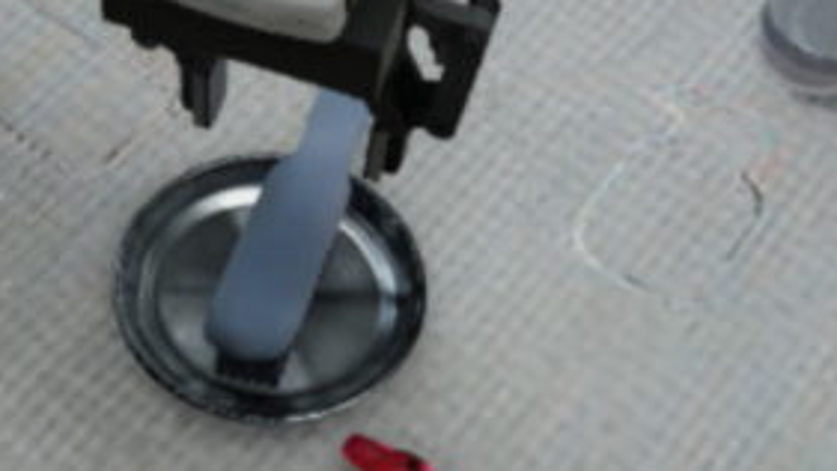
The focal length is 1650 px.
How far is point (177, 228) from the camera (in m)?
0.78
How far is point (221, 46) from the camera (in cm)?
50.8
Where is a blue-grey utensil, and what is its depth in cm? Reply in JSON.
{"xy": [311, 201], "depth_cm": 73.0}
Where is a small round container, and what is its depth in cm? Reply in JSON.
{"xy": [817, 87], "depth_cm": 82.0}
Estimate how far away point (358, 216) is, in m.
0.78
